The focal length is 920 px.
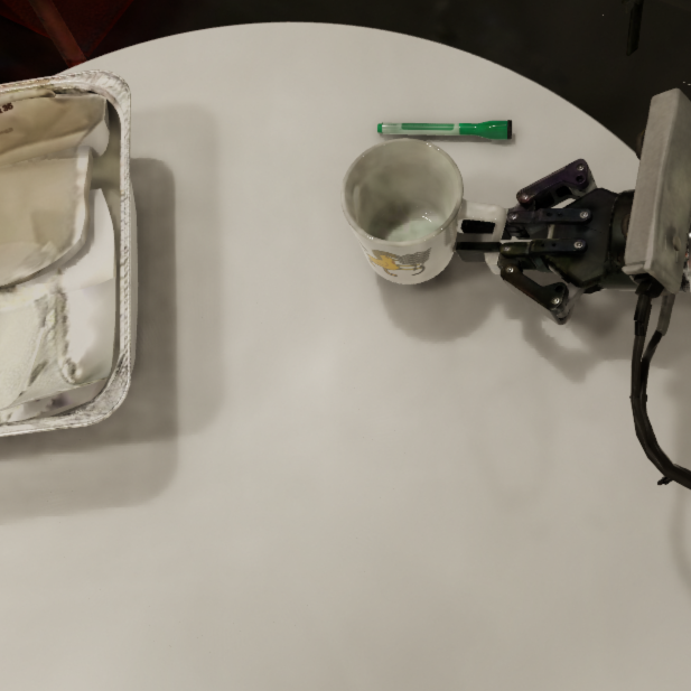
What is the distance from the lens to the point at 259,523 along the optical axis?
2.395 ft

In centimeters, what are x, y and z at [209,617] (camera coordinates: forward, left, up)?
(70.7, 10.5, -21.1)

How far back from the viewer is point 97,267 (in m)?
0.809

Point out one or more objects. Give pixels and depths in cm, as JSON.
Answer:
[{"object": "small whitish packet", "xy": [66, 346], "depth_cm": 77.4}, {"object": "white mug", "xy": [416, 213], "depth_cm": 78.1}, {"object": "green stick", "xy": [451, 128], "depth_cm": 83.0}, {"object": "beige packet", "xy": [5, 176], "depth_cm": 84.1}]

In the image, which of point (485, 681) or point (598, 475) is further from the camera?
point (598, 475)

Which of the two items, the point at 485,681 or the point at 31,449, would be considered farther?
the point at 31,449

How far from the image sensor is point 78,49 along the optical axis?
5.395 ft

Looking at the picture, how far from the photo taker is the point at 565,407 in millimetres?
731

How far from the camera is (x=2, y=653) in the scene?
2.358 feet

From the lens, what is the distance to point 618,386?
73.2cm

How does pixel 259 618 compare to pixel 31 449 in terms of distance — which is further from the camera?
pixel 31 449

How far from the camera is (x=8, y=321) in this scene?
31.48 inches

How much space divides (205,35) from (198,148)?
134 mm

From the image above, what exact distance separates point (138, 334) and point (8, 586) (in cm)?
23.4

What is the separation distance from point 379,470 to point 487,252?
19.4 centimetres

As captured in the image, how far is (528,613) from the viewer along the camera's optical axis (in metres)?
0.676

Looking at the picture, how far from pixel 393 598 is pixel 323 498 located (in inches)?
3.78

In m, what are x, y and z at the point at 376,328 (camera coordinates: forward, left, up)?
(0.780, -0.027, 0.014)
